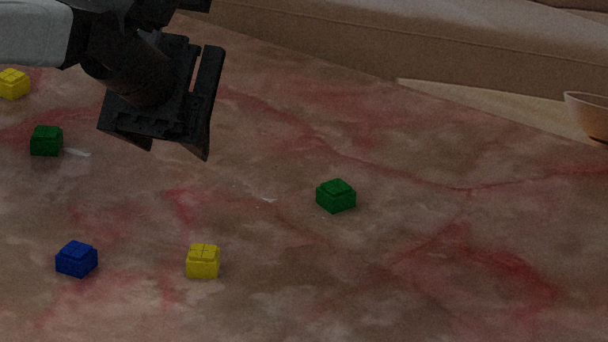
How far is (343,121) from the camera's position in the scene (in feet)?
8.15

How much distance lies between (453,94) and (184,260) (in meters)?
0.48

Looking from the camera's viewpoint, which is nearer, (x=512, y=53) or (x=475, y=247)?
(x=475, y=247)

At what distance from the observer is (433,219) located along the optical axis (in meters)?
2.29

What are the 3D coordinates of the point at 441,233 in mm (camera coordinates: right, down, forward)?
(147, 67, 2270)

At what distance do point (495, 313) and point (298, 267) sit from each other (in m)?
0.21

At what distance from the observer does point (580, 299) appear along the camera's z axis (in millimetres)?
2165

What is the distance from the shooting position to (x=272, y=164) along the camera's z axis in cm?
239.3

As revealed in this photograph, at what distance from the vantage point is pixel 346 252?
2.23 metres

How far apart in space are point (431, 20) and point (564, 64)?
0.18 m

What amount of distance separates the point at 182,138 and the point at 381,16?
0.57 meters

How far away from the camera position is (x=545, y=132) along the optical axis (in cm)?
246.9

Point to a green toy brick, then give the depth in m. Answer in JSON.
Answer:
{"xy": [41, 142], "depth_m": 2.390}

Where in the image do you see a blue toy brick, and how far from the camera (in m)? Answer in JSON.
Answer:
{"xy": [85, 260], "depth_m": 2.176}

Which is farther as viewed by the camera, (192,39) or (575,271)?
(192,39)

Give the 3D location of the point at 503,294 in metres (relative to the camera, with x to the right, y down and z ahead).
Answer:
(0.205, 0.126, 2.171)

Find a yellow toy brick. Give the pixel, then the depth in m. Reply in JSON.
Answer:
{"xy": [196, 263], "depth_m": 2.177}

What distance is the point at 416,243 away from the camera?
2.25 m

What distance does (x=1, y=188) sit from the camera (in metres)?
2.33

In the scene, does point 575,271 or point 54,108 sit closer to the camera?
point 575,271
